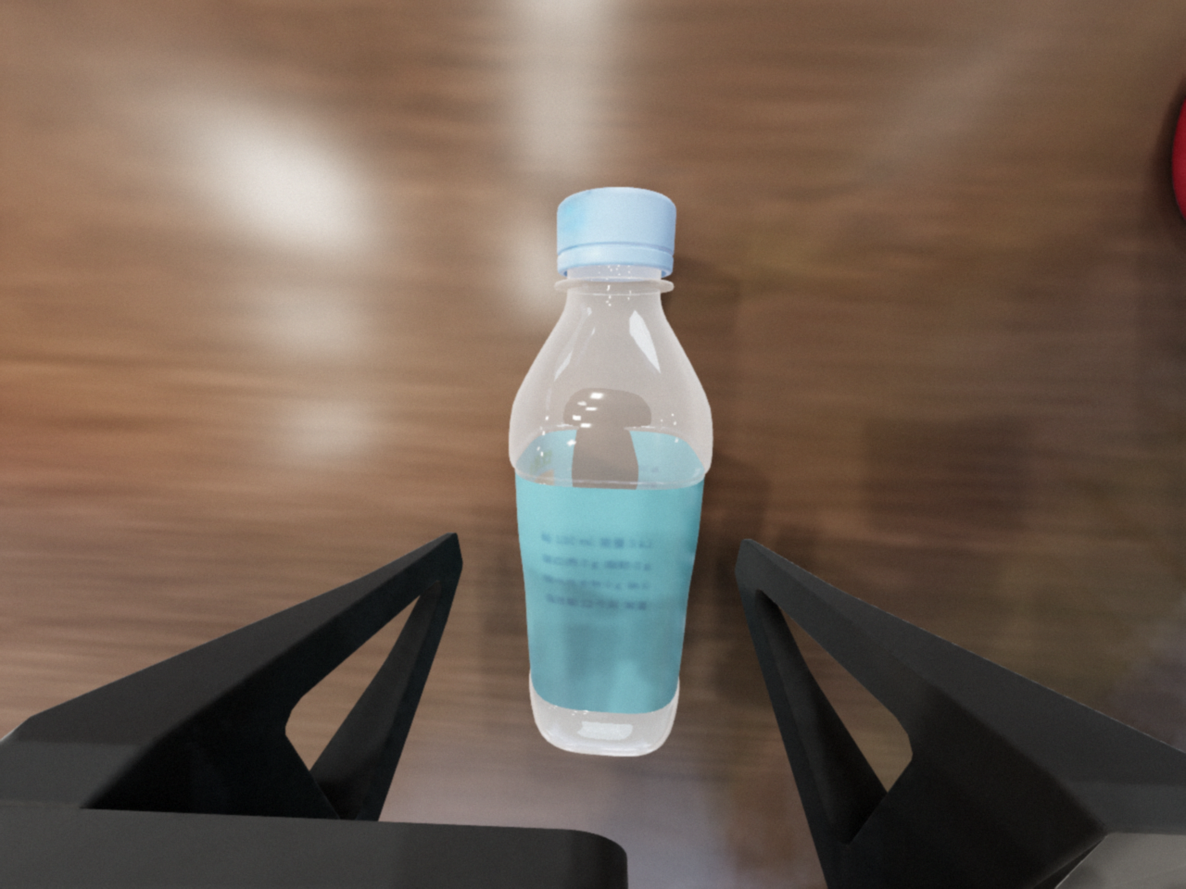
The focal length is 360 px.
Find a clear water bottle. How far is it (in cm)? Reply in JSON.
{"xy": [621, 518], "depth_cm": 8.8}
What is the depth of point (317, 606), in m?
0.067
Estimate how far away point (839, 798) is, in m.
0.073
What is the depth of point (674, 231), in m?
0.088
